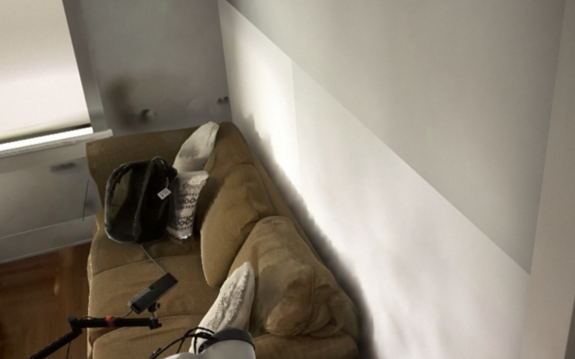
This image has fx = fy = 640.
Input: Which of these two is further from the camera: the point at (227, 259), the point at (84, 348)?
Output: The point at (84, 348) lies farther out.
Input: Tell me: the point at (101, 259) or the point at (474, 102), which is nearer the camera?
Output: That would be the point at (474, 102).
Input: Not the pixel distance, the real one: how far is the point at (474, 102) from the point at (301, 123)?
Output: I get 136cm.
